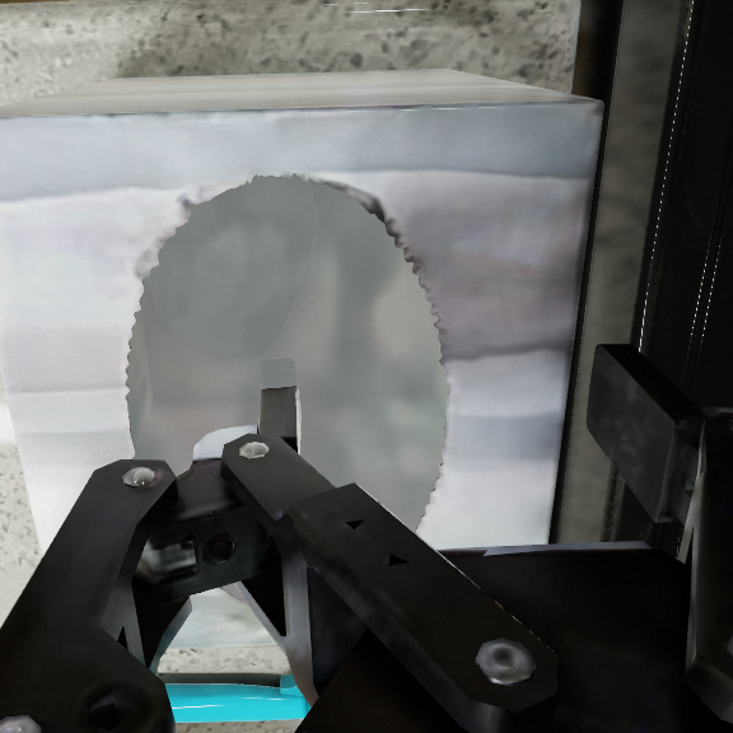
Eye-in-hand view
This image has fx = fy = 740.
Q: how much sideways and how much vertical for the gripper to target the cyan knife at (220,706)
A: 6.6 cm to the left, 21.1 cm down
Q: I'd like to know the vertical offset, gripper frame, from my fingers' line to the surface at (190,8).
A: 8.0 cm up
Q: In the wrist view, how should the gripper be shifted to sit in line with the surface at (144,5)?
A: 8.0 cm to the left, 8.1 cm up
Q: What's the distance from my viewpoint to the cyan knife at (220,706)?
A: approx. 34.0 cm
